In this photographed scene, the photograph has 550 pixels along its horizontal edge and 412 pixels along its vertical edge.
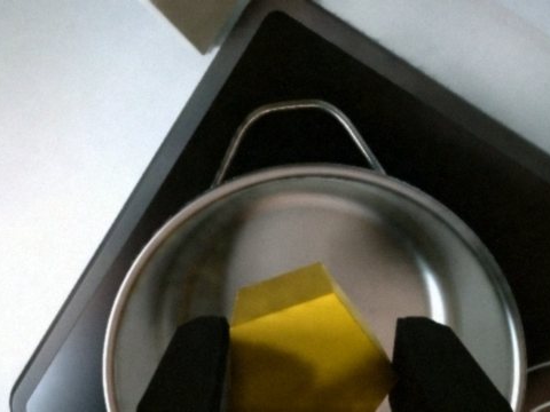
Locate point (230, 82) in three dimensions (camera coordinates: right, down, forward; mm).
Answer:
(-16, -43, 225)

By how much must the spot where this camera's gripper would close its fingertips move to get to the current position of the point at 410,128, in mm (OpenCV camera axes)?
(39, -62, 71)

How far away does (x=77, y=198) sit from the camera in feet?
0.770

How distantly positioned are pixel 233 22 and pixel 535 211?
0.127m

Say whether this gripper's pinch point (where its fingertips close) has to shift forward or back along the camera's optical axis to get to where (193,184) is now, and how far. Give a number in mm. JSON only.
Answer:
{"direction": "forward", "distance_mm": 74}

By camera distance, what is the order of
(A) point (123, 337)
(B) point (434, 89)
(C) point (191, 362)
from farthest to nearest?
(B) point (434, 89) > (A) point (123, 337) > (C) point (191, 362)

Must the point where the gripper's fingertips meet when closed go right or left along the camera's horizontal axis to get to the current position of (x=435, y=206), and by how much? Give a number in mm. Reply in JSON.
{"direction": "right", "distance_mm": 36}

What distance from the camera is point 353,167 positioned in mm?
176

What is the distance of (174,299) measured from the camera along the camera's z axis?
231 millimetres

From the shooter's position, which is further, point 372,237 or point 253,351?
point 372,237

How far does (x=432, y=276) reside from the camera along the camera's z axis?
0.751 feet

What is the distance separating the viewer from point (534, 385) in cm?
23.5

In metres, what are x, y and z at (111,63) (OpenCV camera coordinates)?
(-0.059, -0.051, 0.230)

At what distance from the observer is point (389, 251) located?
0.754ft

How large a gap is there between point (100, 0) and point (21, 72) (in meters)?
0.039

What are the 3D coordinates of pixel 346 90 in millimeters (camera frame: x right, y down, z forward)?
(25, -40, 225)

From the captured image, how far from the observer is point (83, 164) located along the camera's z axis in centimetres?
23.3

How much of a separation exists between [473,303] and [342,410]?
0.265ft

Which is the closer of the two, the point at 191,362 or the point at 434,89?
the point at 191,362

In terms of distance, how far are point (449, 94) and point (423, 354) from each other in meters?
0.118

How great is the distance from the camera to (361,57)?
22.5cm

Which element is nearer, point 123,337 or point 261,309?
point 261,309

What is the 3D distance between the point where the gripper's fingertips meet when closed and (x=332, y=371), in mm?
14

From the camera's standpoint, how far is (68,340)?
0.236 meters

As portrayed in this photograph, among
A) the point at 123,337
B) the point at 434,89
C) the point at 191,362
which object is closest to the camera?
the point at 191,362

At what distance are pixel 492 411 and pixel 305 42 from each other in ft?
0.473

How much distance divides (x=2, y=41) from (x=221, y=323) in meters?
0.148
